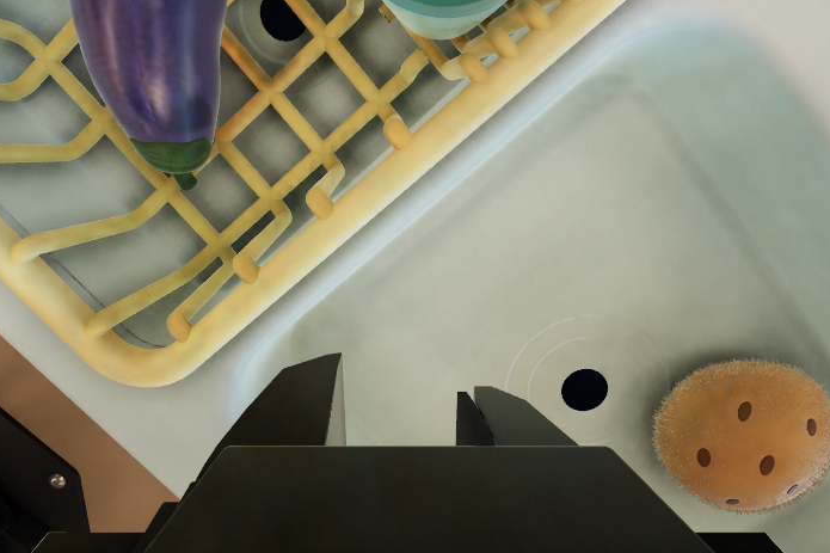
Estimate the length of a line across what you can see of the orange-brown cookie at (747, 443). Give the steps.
Actual size ~ 5.5 cm
Opposite edges: (747, 361), (747, 515)
Size in the image = 515 - 361 = 154 px
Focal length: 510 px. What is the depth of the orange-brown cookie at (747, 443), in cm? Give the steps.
Distance = focal length * actual size / size in the image = 510 * 5.5 / 154 = 18.2 cm
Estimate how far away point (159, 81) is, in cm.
13.2
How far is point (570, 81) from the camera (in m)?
0.117
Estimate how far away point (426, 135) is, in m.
0.112
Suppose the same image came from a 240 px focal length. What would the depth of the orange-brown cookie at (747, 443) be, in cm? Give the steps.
Distance = focal length * actual size / size in the image = 240 * 5.5 / 154 = 8.6 cm
